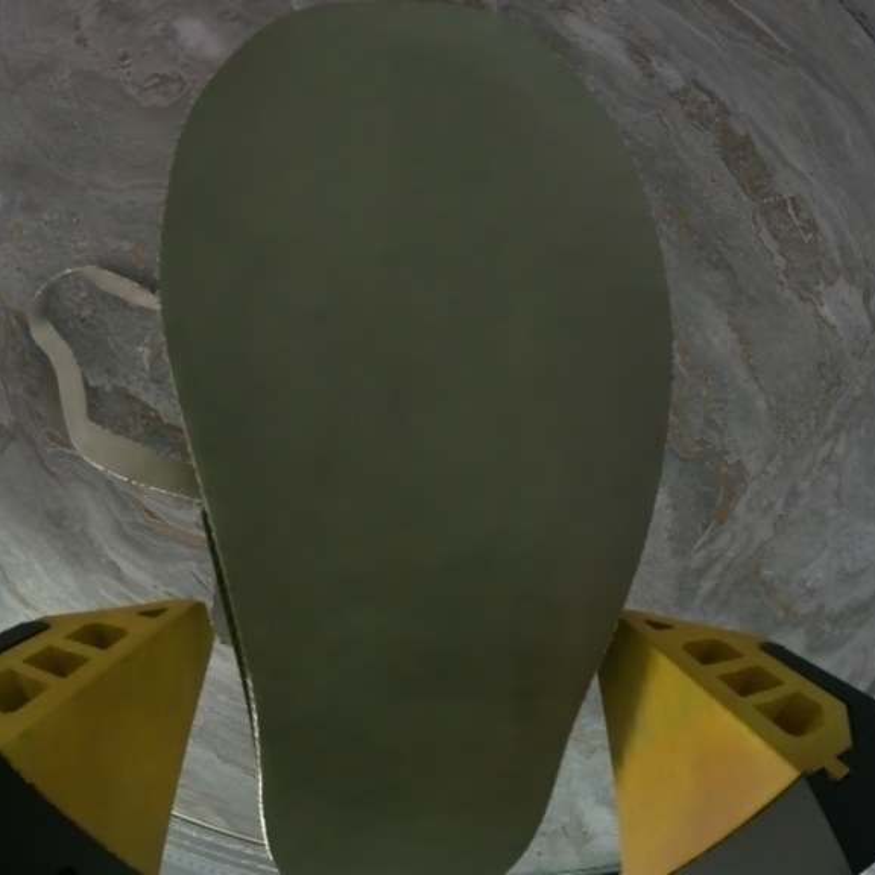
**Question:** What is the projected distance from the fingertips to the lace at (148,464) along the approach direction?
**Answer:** 1.3 cm

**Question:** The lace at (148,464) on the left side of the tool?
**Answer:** yes

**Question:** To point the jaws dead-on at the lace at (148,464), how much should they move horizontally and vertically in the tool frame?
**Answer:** left 6.0 cm, up 3.2 cm

